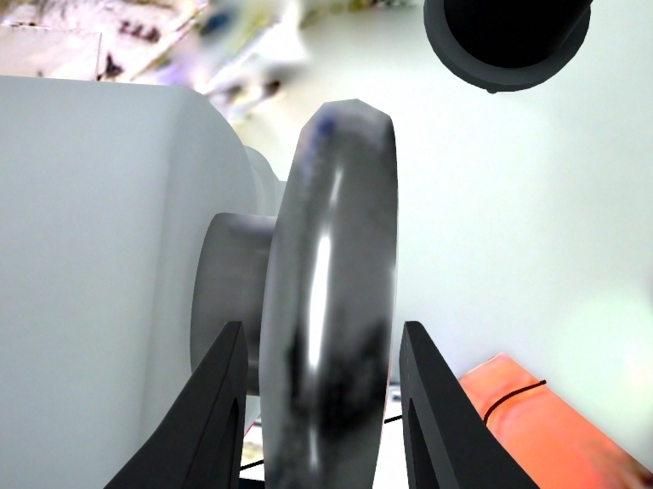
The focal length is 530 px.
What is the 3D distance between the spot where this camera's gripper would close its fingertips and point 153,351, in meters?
0.04

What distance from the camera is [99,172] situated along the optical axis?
128mm

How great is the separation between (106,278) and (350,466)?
0.07 metres

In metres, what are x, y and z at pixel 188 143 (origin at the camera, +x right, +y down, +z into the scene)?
(-0.037, -0.027, 0.142)

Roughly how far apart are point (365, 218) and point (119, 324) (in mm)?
62

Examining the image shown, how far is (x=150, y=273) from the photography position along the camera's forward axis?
12.7cm

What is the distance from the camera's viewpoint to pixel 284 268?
0.400 feet

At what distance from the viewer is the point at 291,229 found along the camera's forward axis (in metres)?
0.12

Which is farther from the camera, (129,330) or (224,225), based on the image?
(224,225)

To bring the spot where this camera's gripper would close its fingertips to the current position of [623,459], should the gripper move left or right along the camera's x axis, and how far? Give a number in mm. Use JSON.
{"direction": "right", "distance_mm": 284}

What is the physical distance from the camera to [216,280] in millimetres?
153

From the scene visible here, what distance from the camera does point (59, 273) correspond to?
125 millimetres

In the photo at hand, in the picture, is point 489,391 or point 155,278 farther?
point 489,391

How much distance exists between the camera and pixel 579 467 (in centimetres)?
50.9

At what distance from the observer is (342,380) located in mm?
112

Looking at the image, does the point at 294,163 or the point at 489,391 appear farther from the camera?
the point at 489,391

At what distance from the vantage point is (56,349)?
124mm

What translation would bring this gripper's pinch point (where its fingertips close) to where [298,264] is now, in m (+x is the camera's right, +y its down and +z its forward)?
(-0.005, -0.016, 0.003)

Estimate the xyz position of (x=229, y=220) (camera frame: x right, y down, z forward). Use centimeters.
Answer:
(-3.1, -0.8, 16.9)

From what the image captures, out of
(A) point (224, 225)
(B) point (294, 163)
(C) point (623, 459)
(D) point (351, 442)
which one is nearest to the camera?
(D) point (351, 442)

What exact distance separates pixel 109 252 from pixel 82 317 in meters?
0.02

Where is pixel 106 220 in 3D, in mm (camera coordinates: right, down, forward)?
(-52, -6, 126)

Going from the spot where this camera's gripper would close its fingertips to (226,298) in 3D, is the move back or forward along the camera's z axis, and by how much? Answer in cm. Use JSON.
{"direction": "forward", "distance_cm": 3.7}

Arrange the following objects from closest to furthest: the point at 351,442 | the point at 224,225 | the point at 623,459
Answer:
the point at 351,442 < the point at 224,225 < the point at 623,459

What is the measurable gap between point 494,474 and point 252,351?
92 mm

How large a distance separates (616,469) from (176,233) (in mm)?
533

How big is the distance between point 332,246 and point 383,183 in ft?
0.07
